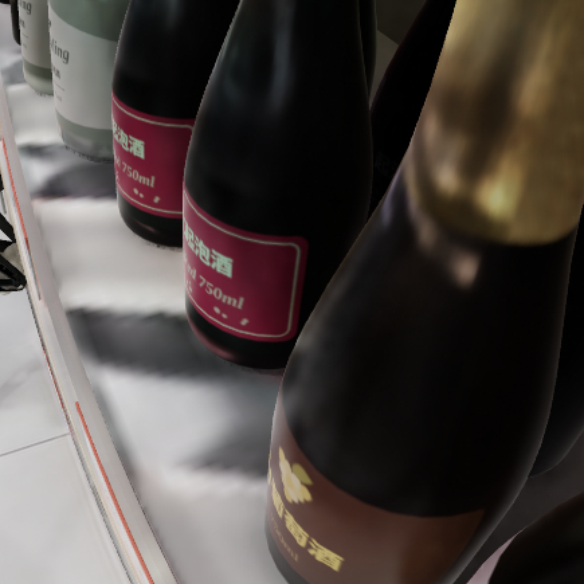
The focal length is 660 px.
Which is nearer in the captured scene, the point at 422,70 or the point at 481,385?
the point at 481,385

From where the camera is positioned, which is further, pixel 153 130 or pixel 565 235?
pixel 153 130

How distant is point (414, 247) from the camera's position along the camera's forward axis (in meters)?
0.118

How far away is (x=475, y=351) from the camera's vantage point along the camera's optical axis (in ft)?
0.397

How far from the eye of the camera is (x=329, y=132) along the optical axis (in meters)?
0.209

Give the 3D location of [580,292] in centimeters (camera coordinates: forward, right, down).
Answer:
(18.0, 8.5, 0.1)

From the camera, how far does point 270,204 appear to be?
21.9cm

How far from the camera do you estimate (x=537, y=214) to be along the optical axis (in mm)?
106

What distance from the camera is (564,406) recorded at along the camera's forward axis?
20.9 centimetres

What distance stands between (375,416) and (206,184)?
121 millimetres

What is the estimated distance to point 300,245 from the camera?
23.0 centimetres

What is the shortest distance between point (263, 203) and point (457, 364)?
11.3 cm

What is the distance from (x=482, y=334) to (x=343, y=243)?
12.6 centimetres

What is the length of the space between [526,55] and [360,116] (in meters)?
0.131

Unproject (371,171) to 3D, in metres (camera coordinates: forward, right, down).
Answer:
(0.239, 0.029, -0.045)

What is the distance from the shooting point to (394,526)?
0.149 meters

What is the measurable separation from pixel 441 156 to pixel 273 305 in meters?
0.148

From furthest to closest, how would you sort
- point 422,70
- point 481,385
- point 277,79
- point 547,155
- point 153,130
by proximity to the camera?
1. point 153,130
2. point 422,70
3. point 277,79
4. point 481,385
5. point 547,155

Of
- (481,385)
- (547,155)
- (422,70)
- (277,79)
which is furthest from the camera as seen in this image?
(422,70)

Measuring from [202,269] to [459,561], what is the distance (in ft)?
0.467

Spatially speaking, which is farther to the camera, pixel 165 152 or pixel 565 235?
pixel 165 152

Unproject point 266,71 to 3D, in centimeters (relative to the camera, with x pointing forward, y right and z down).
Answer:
(19.8, -0.9, -6.8)

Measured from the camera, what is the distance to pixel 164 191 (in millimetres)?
303
